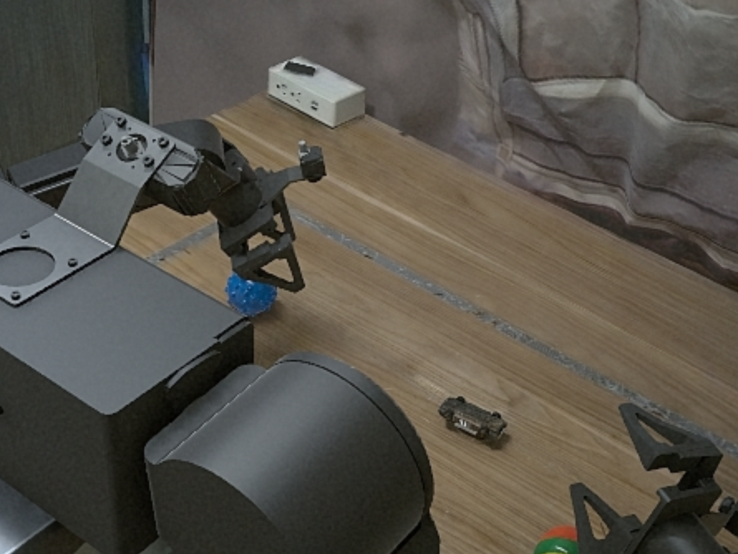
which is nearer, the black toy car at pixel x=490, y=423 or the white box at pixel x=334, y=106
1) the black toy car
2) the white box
1)

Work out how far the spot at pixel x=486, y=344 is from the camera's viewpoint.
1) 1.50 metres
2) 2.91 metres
1)

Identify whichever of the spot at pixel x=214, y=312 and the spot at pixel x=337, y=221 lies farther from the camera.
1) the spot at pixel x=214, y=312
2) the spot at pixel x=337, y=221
2)

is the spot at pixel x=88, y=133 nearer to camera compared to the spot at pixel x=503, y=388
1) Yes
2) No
1)

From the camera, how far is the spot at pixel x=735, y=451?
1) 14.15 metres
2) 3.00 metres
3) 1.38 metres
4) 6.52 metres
3)

